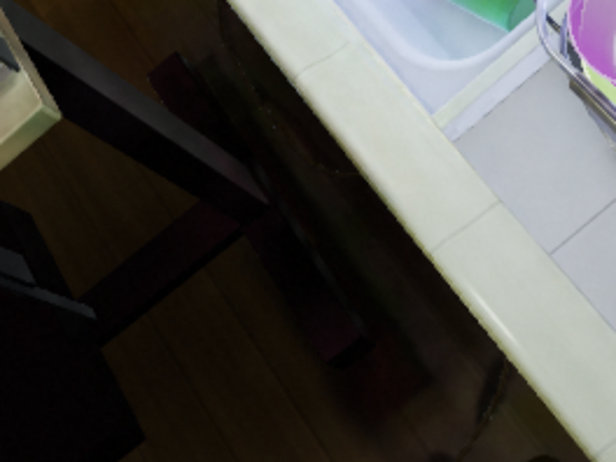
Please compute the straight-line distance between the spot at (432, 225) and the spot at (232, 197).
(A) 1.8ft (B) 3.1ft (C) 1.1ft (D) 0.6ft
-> B
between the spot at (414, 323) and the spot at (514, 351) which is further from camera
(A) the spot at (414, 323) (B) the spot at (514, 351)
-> A
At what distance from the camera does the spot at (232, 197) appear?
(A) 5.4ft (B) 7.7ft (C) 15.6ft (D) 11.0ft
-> A
